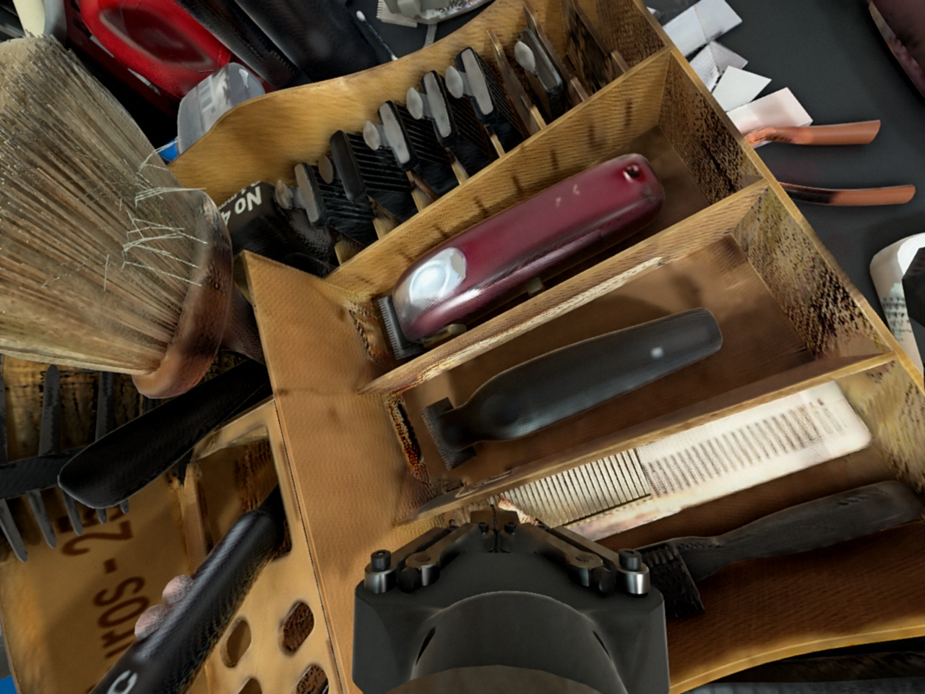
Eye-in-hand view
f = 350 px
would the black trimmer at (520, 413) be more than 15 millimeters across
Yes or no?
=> Yes.
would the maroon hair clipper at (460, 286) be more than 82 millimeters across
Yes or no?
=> No.
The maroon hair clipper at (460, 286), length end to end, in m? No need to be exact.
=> 0.18 meters.
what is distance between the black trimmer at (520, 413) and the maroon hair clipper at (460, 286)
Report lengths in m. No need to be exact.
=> 0.08 meters.
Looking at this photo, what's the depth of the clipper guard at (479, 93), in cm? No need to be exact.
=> 20 centimeters.
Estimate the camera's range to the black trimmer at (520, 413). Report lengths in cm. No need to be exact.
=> 18 centimeters.
